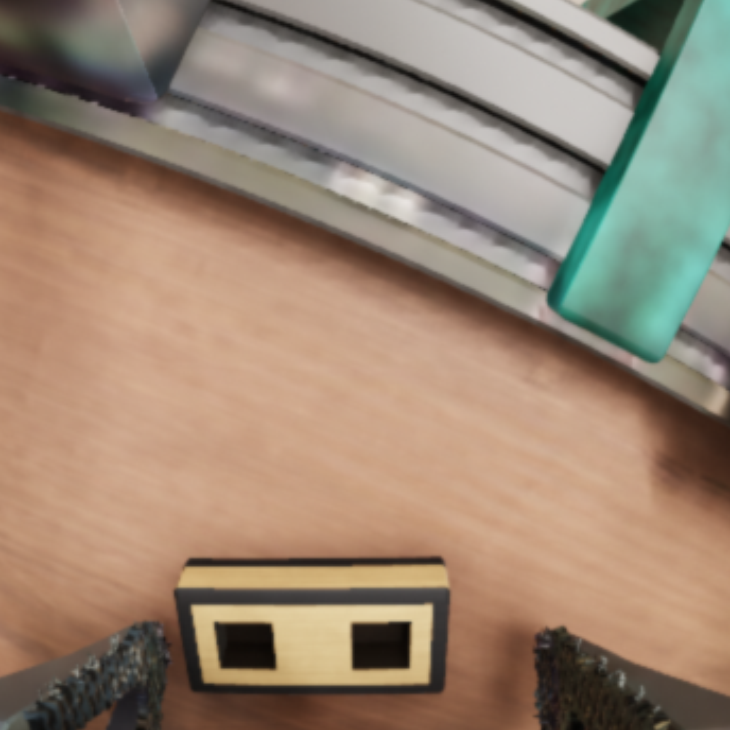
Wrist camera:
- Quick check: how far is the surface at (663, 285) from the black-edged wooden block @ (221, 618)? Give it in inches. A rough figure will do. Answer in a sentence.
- The 3D distance between the surface at (663, 285) and the black-edged wooden block @ (221, 618) comes to 5 inches.
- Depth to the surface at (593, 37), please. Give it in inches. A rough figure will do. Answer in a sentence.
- The camera depth at the surface at (593, 37) is 5 inches.
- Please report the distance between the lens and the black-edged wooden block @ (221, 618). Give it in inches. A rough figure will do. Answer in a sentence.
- Looking through the camera, the black-edged wooden block @ (221, 618) is about 6 inches away.
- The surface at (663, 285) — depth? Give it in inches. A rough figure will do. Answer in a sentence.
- In this image, the depth of the surface at (663, 285) is roughly 5 inches.
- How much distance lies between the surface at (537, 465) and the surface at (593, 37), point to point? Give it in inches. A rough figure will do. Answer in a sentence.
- The Euclidean distance from the surface at (537, 465) to the surface at (593, 37) measures 4 inches.
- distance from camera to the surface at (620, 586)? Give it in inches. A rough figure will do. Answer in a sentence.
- From the viewpoint of this photo, the surface at (620, 586) is 7 inches away.
